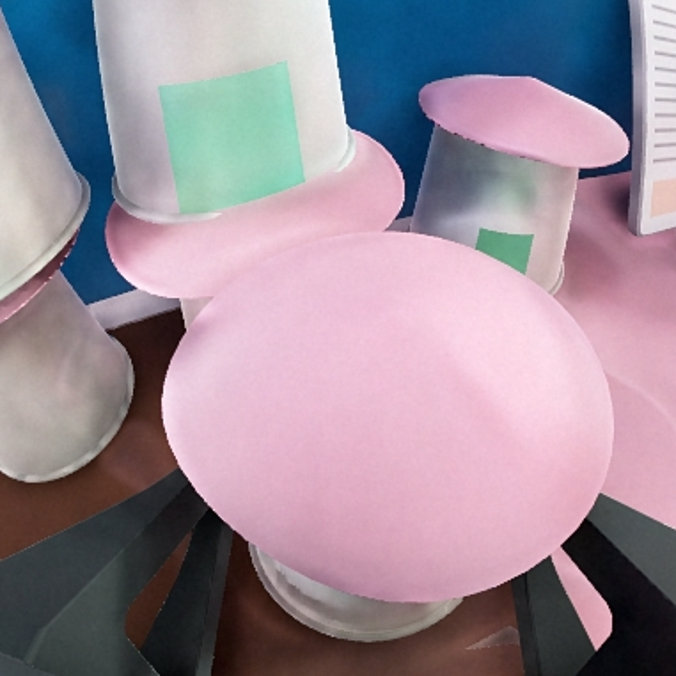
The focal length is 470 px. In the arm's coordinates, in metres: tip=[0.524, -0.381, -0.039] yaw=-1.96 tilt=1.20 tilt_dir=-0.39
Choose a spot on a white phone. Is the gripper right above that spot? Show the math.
White phone: pixel (660, 75)
Spot straight below the gripper: (366, 500)
Offset right in the image ≈ 0.144 m
Offset up in the image ≈ 0.160 m
Image right, in the arm's axes = (cos(yaw), sin(yaw)) = (cos(-1.96), sin(-1.96)) = (-0.379, -0.925)
Image up, in the arm's axes = (-sin(yaw), cos(yaw)) = (0.925, -0.379)
Move = offset right × image right + offset up × image up = 0.144 × (-0.379, -0.925) + 0.160 × (0.925, -0.379) = (0.093, -0.194) m
Goal = tip + move = (0.524, -0.381) + (0.093, -0.194) = (0.617, -0.575) m
Length of the move = √(0.093² + (-0.194)²) = 0.215 m
Lined up (within 0.02 m)? 0.215 ≥ 0.02, so no
